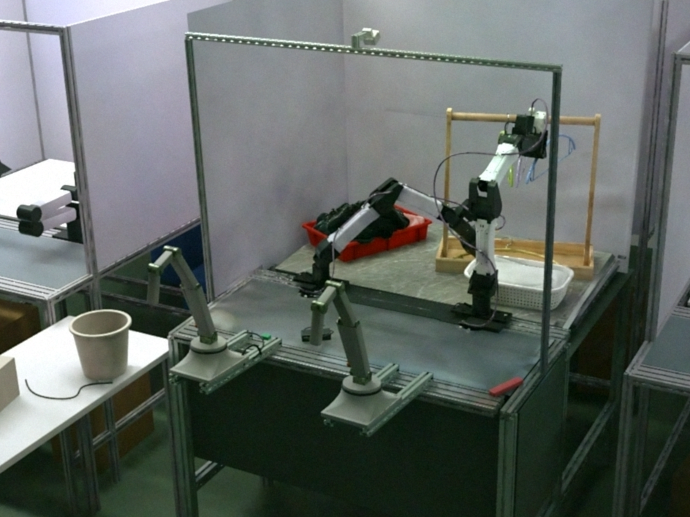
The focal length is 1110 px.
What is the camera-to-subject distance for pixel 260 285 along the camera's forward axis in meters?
4.019

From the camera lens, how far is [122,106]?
4161 millimetres

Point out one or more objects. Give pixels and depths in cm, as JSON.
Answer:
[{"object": "red plastic basket", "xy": [379, 243], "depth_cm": 426.1}, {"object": "pail", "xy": [110, 340], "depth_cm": 352.9}, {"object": "wooden clothes rack", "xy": [564, 252], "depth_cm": 420.8}, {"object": "white basket", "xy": [512, 287], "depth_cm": 376.6}]

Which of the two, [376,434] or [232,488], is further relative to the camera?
[232,488]

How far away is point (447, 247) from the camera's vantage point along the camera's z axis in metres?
4.186

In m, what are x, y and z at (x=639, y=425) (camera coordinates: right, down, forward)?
(0.973, 0.551, 3.675)

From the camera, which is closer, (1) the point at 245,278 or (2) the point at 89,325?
(2) the point at 89,325

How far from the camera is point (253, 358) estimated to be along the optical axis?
3.407 meters

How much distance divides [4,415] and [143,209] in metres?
1.216

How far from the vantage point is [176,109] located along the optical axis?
446.3 cm

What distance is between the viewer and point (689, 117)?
3.524 meters

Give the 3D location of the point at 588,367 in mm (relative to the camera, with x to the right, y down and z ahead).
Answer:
(1106, 497, 5067)

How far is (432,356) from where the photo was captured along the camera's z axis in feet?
11.404

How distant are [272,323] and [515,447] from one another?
0.938 m

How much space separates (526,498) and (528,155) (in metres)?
1.162

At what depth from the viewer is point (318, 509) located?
4317 millimetres

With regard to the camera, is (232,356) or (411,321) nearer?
(232,356)

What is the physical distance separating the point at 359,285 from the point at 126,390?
1248 mm
